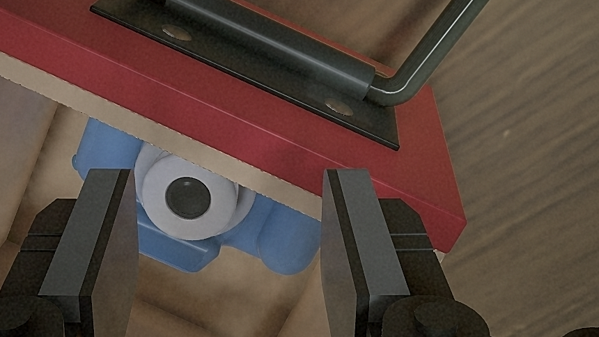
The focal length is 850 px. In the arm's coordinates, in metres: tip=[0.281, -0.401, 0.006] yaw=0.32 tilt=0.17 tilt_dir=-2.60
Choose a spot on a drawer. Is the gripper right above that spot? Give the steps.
Drawer: at (139, 46)
Going straight down, the gripper lands at: (290, 42)
Gap right in the picture: about -0.032 m
Gap up in the picture: about 0.008 m
Picture right, in the arm's axes = (cos(yaw), sin(yaw)) = (cos(0.32), sin(0.32)) = (0.949, 0.315)
Picture up, in the arm's axes = (-sin(yaw), cos(yaw)) = (-0.315, 0.949)
Move = gap right * picture right + gap up * picture up = -0.032 * (0.949, 0.315) + 0.008 * (-0.315, 0.949) = (-0.033, -0.002) m
Goal = tip + move = (0.281, -0.401) + (-0.033, -0.002) = (0.248, -0.403) m
Length of the move = sqrt((-0.033)^2 + (-0.002)^2) = 0.033 m
Lined up (within 0.02 m)? 0.033 >= 0.02, so no
